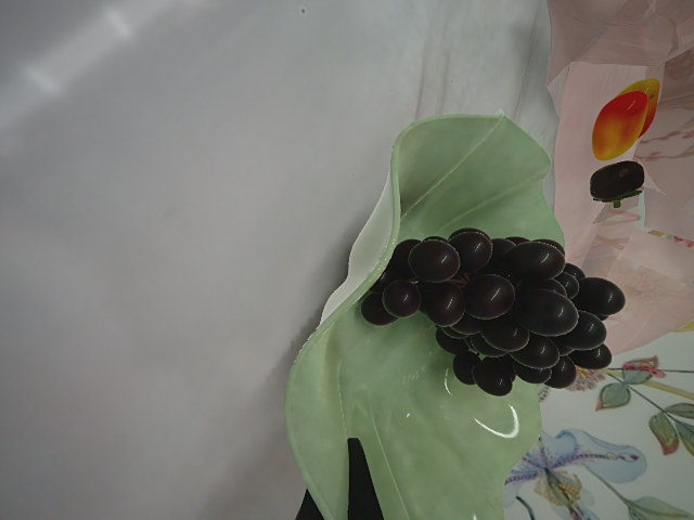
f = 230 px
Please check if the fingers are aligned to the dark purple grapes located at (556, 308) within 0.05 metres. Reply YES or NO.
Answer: NO.
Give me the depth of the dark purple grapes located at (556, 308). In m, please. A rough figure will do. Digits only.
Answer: 0.08
